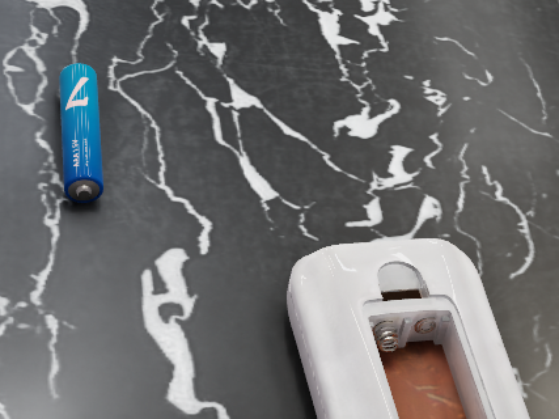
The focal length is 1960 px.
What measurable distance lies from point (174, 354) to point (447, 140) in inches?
4.45

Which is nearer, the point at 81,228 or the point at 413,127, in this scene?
the point at 81,228

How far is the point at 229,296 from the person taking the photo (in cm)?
50.2

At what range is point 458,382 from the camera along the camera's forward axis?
0.480m

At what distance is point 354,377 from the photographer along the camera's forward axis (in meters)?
0.467

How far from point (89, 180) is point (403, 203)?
8.7 centimetres

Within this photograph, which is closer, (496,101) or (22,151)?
(22,151)

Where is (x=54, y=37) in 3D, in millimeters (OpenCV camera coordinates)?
(-64, -49, 556)

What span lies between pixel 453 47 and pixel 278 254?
0.336 feet

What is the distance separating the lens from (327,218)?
526 mm

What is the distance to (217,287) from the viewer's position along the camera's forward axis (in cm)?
50.4

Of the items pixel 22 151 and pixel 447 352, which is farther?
pixel 22 151

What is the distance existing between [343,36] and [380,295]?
4.71 inches

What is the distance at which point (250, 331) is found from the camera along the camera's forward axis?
496 mm

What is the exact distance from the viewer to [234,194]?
52.7cm

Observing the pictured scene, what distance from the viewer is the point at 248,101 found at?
0.551 m

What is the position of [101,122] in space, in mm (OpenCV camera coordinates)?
(-49, -24, 537)
